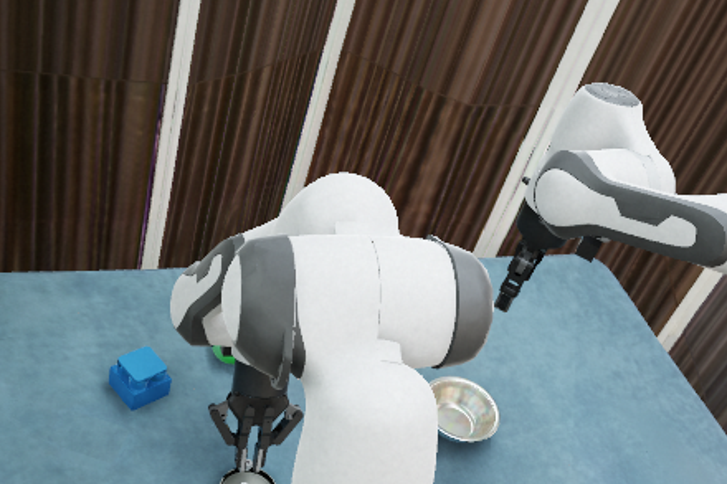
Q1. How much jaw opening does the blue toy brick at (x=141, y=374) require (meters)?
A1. ~0.09 m

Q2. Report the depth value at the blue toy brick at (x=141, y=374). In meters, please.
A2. ~1.29 m

